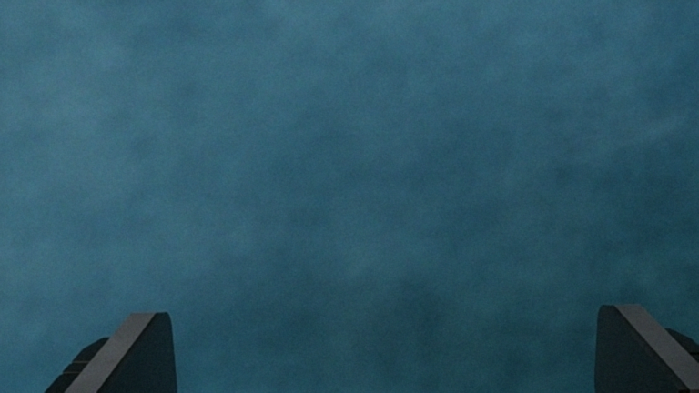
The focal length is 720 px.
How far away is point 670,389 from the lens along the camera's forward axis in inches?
4.25

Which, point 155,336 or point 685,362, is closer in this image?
point 685,362

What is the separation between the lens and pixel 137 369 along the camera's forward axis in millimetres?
124

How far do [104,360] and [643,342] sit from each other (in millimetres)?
91

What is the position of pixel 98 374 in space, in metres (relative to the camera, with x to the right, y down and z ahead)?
(-0.040, 0.029, 0.115)

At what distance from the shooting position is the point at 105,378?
113 mm

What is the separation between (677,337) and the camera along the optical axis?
0.433 ft

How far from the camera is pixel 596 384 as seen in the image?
0.144 meters

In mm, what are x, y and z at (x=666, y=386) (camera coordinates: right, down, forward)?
(48, 29, 109)

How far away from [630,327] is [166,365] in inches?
3.44

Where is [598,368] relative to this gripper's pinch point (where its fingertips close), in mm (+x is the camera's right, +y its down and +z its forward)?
(43, 4, -8)

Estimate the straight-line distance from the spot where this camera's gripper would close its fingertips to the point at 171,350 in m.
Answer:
0.043

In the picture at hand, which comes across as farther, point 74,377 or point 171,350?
point 171,350

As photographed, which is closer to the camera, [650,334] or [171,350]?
[650,334]

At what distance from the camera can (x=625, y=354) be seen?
0.127 metres

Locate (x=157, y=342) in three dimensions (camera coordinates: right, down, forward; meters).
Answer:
(-0.036, 0.028, 0.135)

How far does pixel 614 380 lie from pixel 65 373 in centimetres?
9.9

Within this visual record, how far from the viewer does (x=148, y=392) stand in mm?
129

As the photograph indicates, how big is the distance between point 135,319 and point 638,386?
9.2 cm

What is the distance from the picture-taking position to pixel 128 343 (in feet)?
0.414

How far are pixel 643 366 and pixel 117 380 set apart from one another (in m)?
0.086

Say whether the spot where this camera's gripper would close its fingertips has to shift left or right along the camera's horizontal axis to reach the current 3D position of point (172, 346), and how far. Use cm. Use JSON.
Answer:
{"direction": "left", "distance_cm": 4.3}

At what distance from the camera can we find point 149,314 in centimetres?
13.9

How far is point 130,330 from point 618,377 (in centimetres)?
9.0
